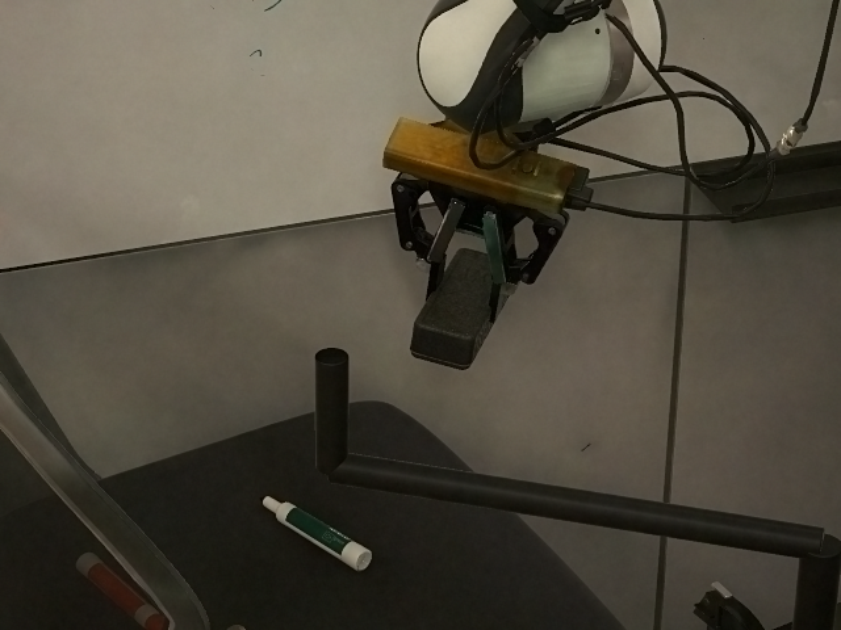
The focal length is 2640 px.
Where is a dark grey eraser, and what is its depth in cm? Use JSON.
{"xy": [442, 328], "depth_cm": 202.5}
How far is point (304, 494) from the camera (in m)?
2.133
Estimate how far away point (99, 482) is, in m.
2.140
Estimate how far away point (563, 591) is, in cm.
203.4
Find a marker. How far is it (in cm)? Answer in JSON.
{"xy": [342, 550], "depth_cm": 204.8}
